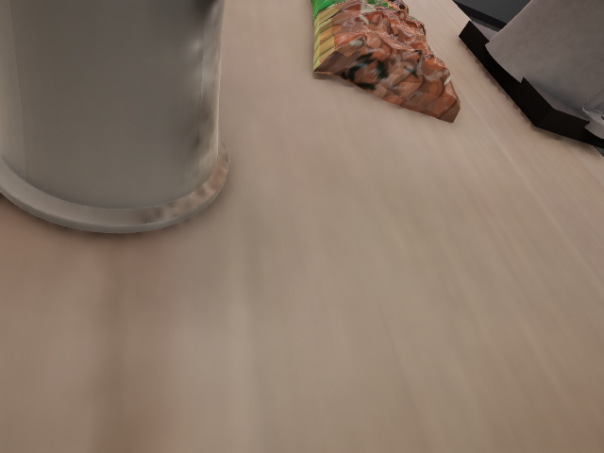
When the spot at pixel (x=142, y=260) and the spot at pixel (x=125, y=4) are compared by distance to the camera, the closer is the spot at pixel (x=125, y=4).
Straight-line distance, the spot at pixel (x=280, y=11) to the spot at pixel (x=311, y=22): 1.0 inches.
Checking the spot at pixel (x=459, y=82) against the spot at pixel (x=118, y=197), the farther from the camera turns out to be the spot at pixel (x=459, y=82).
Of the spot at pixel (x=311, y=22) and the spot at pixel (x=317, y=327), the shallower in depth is the spot at pixel (x=317, y=327).
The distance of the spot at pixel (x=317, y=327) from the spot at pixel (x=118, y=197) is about 2.8 inches.
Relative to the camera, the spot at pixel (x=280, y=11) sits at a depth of 10.3 inches.
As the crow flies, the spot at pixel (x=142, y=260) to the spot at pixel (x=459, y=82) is 12.2 inches.
